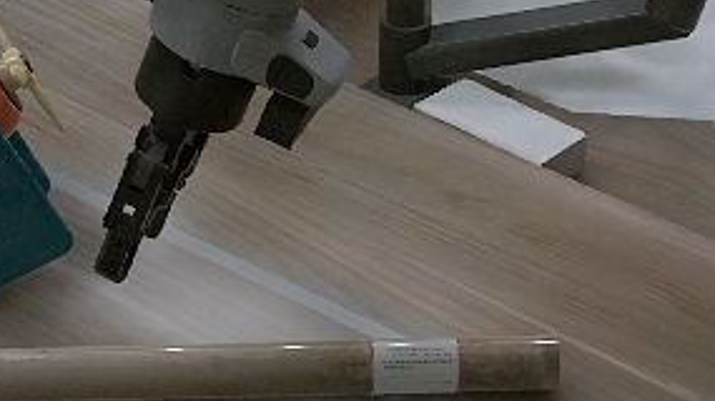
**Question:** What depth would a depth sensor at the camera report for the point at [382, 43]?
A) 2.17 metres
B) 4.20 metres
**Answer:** A

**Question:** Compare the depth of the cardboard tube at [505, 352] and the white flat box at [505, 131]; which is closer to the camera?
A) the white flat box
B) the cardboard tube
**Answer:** B

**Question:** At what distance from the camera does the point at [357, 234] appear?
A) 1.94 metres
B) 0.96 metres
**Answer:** A

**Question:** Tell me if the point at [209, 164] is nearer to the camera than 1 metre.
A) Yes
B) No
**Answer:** B

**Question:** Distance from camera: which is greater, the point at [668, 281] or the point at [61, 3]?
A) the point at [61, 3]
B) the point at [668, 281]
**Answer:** A

